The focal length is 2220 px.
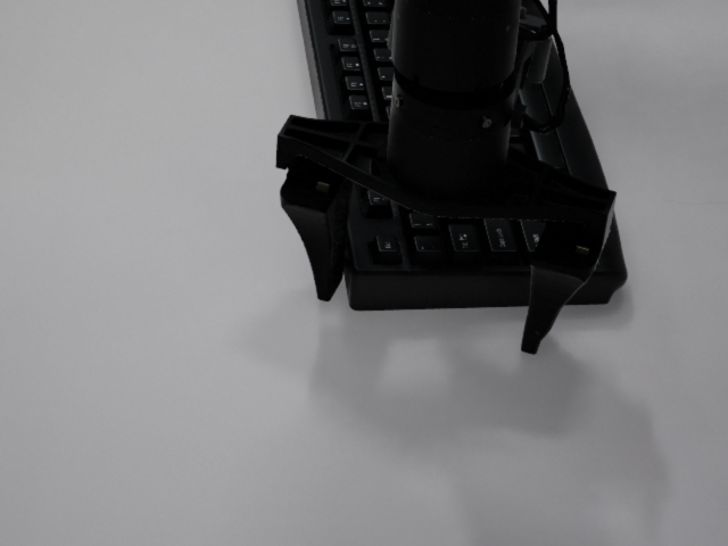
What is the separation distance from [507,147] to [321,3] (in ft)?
0.92

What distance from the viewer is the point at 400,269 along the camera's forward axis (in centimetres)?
110.8

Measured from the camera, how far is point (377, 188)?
1051 mm

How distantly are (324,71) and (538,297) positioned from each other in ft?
0.77

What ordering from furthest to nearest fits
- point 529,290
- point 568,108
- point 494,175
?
point 568,108
point 529,290
point 494,175

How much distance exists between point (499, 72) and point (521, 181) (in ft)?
0.23

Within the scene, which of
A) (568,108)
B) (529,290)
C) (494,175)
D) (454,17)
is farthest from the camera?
(568,108)

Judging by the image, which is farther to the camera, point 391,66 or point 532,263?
point 391,66

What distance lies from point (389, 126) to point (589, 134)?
0.21 meters

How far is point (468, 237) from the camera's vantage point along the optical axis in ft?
3.69

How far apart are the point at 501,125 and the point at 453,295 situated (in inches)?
4.85

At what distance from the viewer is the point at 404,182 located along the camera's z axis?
1045mm

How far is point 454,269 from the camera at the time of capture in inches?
43.80

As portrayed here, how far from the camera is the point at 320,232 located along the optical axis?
1086 mm

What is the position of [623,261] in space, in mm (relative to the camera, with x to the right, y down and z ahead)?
(133, -6, 1141)

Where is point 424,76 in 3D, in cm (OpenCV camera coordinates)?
(2.7, -8.8, 100.1)

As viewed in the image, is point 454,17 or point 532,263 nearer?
point 454,17

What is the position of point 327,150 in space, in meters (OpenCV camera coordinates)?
(-0.018, -0.059, 1.073)

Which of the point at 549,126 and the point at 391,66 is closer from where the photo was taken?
the point at 549,126

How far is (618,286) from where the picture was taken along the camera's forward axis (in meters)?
1.13

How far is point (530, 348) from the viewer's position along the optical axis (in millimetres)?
1099

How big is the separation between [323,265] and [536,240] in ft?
0.36

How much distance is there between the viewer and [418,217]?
1133mm
